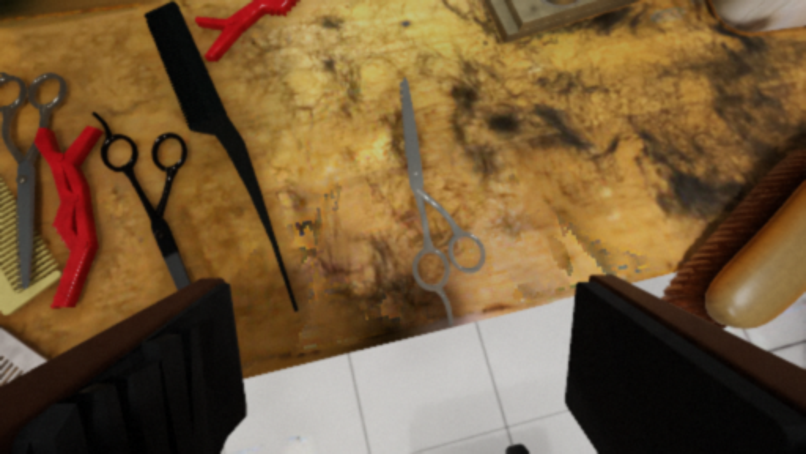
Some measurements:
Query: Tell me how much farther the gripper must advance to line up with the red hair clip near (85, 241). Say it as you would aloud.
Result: fourteen centimetres
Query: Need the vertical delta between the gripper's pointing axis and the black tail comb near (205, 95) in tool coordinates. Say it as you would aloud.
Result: up seven centimetres
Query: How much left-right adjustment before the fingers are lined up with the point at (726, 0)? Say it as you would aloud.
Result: right twenty-three centimetres
